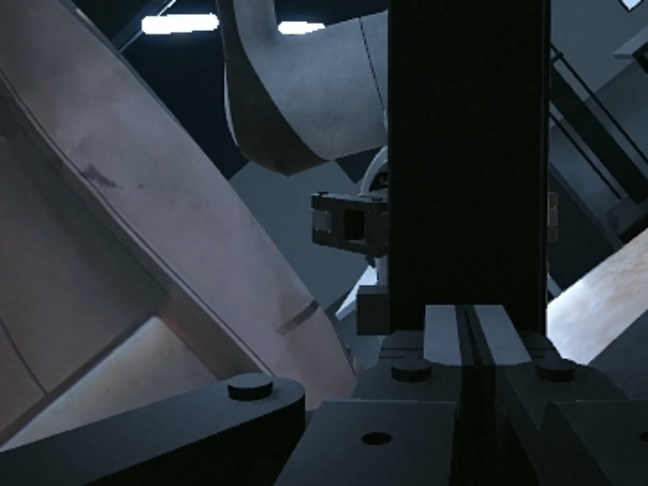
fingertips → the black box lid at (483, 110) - 0.046 meters
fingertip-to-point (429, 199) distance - 0.031 meters
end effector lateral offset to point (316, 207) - left 0.059 meters
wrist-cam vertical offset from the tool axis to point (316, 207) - up 0.003 meters
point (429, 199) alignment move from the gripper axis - left 0.006 meters, up 0.029 meters
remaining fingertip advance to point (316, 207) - 0.241 meters
